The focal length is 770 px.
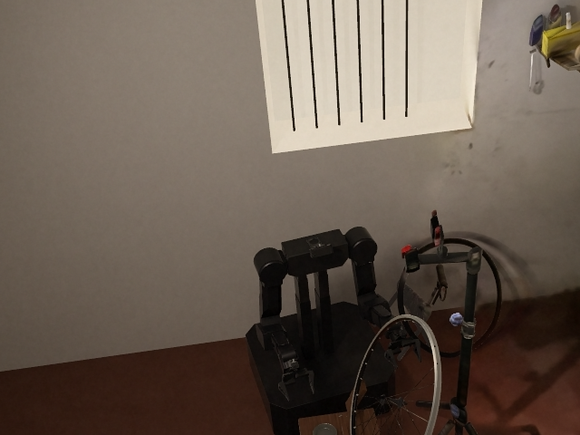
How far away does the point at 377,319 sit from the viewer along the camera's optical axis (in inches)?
129.16

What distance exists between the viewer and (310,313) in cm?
350.9

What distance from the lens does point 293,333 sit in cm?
382.1

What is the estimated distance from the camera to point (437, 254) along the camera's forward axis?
272.3 centimetres

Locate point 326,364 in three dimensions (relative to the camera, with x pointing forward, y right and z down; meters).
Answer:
(3.619, 0.173, 0.694)

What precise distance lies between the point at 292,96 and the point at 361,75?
1.107 feet

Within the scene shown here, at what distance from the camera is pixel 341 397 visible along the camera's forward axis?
11.386 ft

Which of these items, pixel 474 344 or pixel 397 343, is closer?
pixel 397 343

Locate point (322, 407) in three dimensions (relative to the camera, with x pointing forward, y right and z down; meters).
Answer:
(3.470, 0.145, 0.858)

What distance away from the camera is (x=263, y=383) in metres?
3.552

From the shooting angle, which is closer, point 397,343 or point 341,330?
point 397,343

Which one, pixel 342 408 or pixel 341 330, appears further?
pixel 341 330

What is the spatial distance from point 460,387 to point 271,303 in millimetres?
850

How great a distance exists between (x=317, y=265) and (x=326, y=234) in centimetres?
14.5

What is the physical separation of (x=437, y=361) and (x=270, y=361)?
1.193 metres

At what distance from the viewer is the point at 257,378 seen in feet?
12.193

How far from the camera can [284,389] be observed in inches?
118.80

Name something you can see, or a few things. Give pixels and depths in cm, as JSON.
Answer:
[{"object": "black bike repair stand", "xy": [467, 339], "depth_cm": 294.0}, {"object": "thin dark tyre", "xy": [489, 332], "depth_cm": 397.4}, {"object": "yellow container", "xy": [560, 37], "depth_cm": 314.3}]
